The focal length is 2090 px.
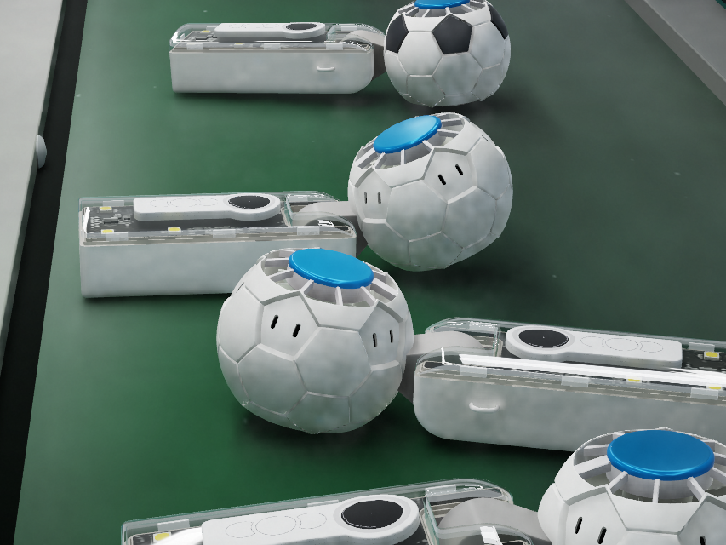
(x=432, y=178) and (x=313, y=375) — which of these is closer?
(x=313, y=375)

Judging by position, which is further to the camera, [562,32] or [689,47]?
[562,32]

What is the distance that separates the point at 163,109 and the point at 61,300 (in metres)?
0.28

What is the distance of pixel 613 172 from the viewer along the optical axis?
974 mm

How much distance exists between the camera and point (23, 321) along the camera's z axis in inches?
30.76

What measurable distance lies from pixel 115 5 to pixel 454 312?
550 mm

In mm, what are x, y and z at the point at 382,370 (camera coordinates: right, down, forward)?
(6, 31, 671)

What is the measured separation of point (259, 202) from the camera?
818 millimetres

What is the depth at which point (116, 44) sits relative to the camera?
3.904 ft

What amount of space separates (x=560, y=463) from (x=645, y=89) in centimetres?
47.9

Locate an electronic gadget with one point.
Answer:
(339, 60)

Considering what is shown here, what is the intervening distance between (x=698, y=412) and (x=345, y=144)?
1.252ft

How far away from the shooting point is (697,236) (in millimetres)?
890

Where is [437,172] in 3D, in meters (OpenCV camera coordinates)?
(0.028, -0.038, 0.798)

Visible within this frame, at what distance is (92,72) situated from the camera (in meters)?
1.13

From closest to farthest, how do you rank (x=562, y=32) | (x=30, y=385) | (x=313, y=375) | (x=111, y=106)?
(x=313, y=375) → (x=30, y=385) → (x=111, y=106) → (x=562, y=32)

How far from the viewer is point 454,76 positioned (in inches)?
41.12

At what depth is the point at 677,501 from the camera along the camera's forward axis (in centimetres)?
54.9
